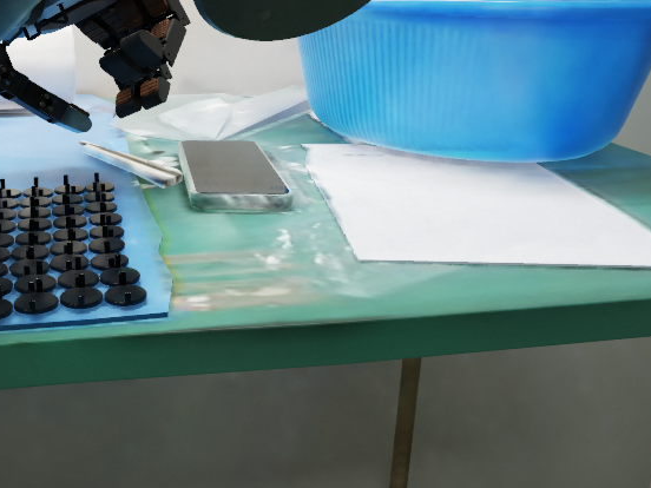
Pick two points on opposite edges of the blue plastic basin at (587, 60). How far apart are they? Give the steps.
Physical size ~ 31.0 cm
Edge pixels: (302, 66), (646, 79)
Size in the image = sqrt((646 - 302)**2 + (79 - 66)**2) = 344 px
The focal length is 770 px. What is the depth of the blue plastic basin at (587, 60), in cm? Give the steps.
Depth = focal length * physical size / size in the image = 770 * 31.0 / 344 = 69.4 cm
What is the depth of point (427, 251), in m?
0.491
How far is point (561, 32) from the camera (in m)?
0.626
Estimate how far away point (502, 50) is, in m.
0.636
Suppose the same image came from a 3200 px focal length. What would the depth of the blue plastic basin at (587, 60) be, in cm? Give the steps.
Depth = focal length * physical size / size in the image = 3200 * 31.0 / 344 = 288.4 cm
